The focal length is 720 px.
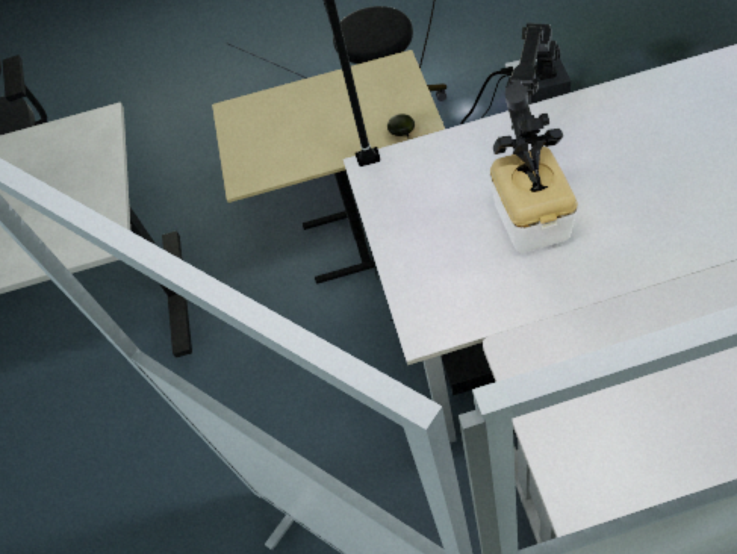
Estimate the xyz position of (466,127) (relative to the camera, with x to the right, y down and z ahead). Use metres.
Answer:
(0.326, -0.493, 2.392)

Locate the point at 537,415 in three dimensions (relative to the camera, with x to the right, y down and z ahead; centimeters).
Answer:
(42.5, 34.7, 178.2)

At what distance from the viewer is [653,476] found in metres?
1.649

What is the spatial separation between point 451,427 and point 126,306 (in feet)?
5.127

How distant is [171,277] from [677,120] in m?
1.893

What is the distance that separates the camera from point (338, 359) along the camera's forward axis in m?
0.790

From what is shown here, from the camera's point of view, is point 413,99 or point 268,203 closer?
point 413,99

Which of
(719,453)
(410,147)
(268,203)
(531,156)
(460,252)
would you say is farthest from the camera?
(268,203)

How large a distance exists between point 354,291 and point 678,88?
56.98 inches

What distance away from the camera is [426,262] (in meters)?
2.107

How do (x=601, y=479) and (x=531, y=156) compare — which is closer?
(x=601, y=479)

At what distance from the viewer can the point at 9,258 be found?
96.16 inches

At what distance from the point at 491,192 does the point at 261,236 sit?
137.5 cm

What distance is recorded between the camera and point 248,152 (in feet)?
8.485

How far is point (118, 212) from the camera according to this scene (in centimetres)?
247.9

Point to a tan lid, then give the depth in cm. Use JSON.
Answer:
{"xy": [544, 203], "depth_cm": 191.5}

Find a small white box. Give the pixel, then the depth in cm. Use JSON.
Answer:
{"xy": [562, 230], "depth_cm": 200.6}

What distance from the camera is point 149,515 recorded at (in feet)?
8.599

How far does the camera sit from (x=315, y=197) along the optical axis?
3367 millimetres
